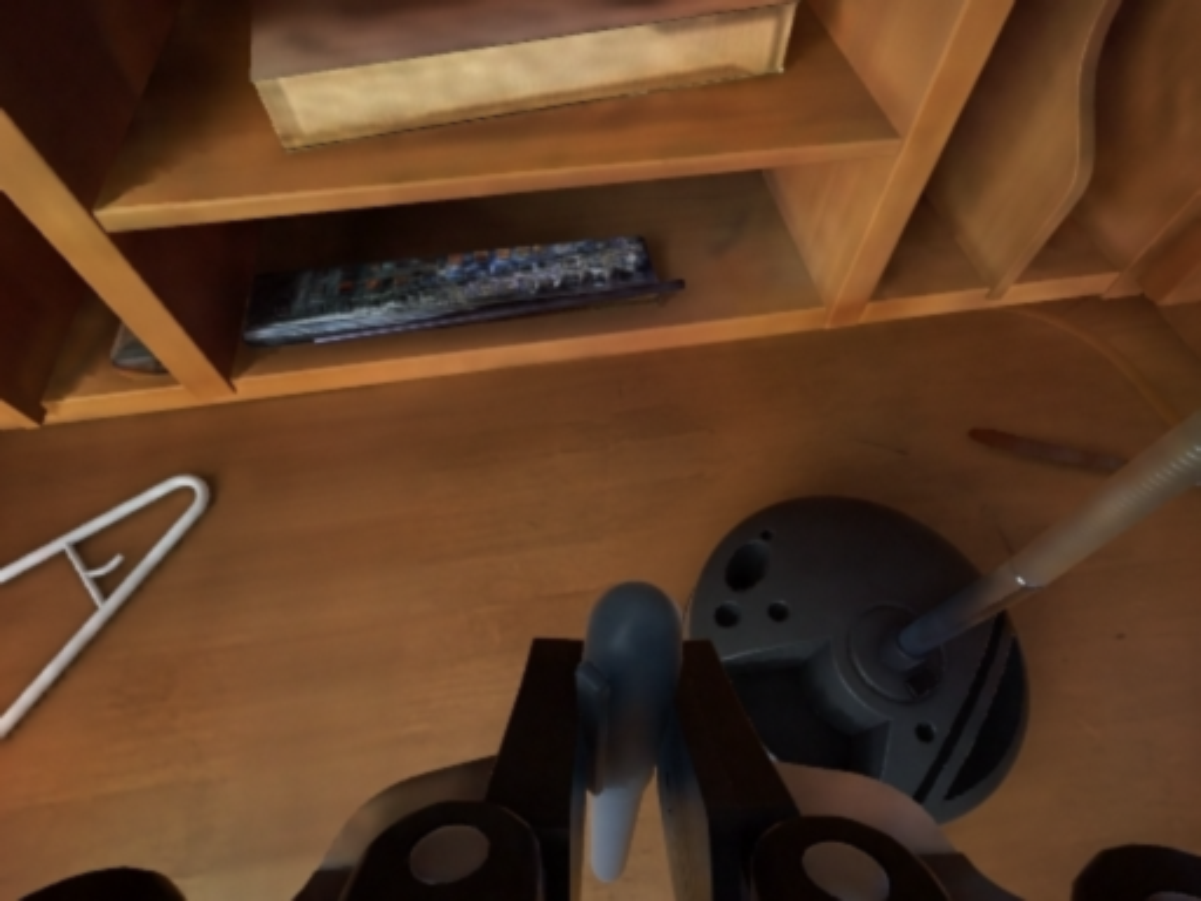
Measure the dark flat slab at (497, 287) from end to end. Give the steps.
Real size ≈ 17.6 cm
Endpoints: (246, 313), (653, 272)
Size in the image = √((653 − 246)² + (313 − 272)²) = 409 px
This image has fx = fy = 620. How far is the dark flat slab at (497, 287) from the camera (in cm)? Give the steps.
Distance = focal length × real size ÷ size in the image = 620 × 17.6 ÷ 409 = 26.7 cm
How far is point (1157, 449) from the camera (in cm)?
13.3
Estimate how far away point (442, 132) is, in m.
0.212
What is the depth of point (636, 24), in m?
0.203
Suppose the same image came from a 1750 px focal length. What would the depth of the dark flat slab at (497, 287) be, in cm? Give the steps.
Distance = focal length × real size ÷ size in the image = 1750 × 17.6 ÷ 409 = 75.3 cm
